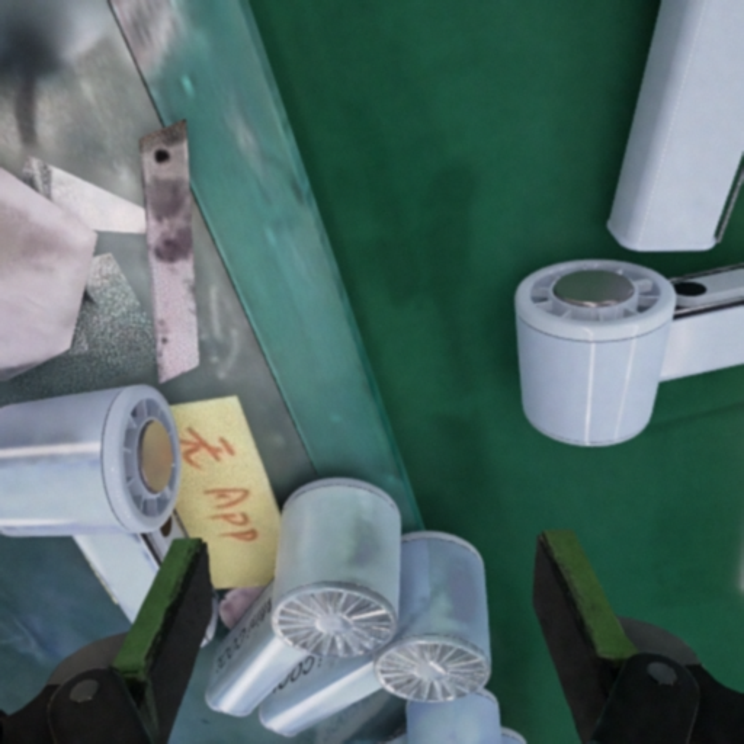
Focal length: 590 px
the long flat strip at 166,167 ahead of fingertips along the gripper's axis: 9.4 cm
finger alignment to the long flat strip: Left 7.3 cm, up 9.1 cm
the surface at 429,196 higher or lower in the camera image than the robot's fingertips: Higher
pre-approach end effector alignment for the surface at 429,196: Right 2.5 cm, up 7.8 cm
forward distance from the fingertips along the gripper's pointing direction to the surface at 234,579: 13.0 cm
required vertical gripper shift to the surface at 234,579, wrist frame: Down 12.1 cm
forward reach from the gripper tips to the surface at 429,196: 12.3 cm
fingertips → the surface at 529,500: 19.9 cm
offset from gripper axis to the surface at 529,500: Right 9.0 cm, down 8.8 cm
